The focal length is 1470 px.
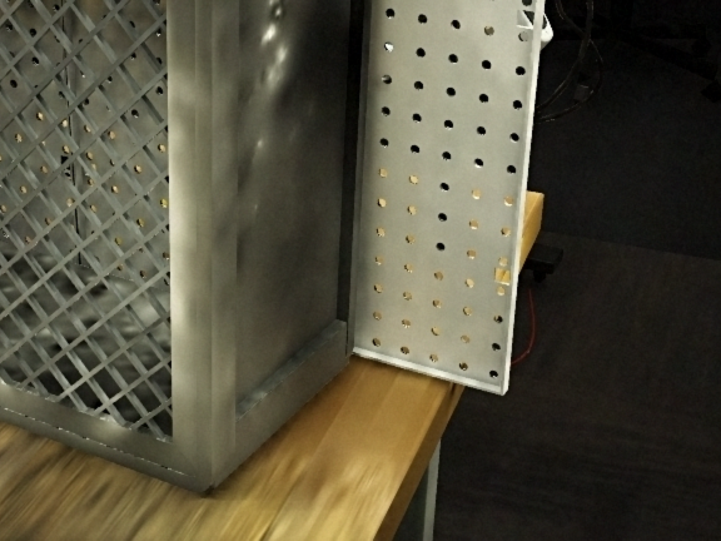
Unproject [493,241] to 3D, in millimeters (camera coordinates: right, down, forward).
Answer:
(100, -22, 1103)

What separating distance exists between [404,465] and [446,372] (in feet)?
0.415

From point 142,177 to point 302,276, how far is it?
8.61 inches

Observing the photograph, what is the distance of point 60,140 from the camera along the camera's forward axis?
1.260 metres

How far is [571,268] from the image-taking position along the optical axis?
2.997m

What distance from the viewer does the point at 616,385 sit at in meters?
2.602

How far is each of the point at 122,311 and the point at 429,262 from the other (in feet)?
0.880

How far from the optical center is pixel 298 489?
1038mm

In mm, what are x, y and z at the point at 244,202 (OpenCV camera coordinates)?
(-77, -45, 978)

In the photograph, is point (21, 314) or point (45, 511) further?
point (21, 314)

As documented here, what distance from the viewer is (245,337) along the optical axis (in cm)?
103.0

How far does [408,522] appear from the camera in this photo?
65.37 inches

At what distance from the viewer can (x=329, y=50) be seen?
1034mm

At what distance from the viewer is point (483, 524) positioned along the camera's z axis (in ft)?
7.306

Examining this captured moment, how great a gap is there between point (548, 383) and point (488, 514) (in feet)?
1.344

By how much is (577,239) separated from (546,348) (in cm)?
47.8

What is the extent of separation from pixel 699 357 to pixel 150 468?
1831 mm

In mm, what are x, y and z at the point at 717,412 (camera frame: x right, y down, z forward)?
(615, 244, 2536)

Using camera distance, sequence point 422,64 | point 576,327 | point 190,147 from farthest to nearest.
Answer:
point 576,327
point 422,64
point 190,147

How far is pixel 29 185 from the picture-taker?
51.17 inches

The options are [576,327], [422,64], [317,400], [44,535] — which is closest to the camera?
[44,535]

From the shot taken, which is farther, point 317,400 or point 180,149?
point 317,400
